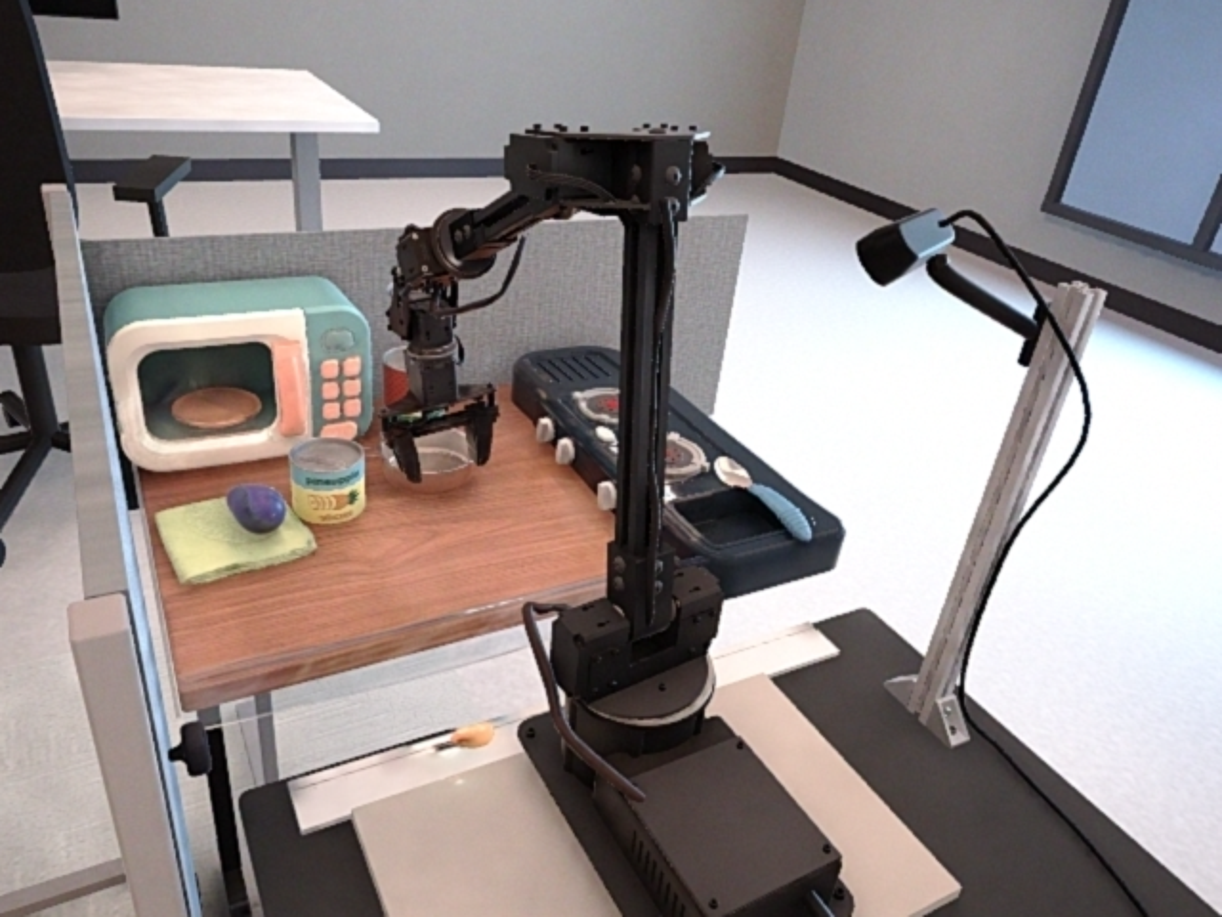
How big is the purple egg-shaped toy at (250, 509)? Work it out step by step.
Real size ≈ 4.8 cm
Endpoints: (229, 509), (285, 509)
Size in the image = 285 - 229 = 56 px
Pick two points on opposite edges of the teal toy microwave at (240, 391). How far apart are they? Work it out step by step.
Real size ≈ 17.8 cm
Endpoints: (233, 281), (245, 462)
Size in the image = √((245 - 233)² + (462 - 281)²) = 181 px
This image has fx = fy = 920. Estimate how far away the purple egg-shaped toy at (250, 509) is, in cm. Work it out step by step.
Distance from the camera = focal length × real size / size in the image = 920 × 4.8 / 56 = 78.9 cm
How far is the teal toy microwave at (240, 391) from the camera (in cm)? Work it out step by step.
Distance from the camera = focal length × real size / size in the image = 920 × 17.8 / 181 = 90.5 cm
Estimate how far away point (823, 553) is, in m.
0.83
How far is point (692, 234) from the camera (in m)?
1.16
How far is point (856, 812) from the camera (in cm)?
60.3
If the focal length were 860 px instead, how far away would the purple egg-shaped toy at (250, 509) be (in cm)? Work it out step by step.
Distance from the camera = focal length × real size / size in the image = 860 × 4.8 / 56 = 73.7 cm
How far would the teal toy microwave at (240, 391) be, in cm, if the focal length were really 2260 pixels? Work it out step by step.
Distance from the camera = focal length × real size / size in the image = 2260 × 17.8 / 181 = 222.3 cm
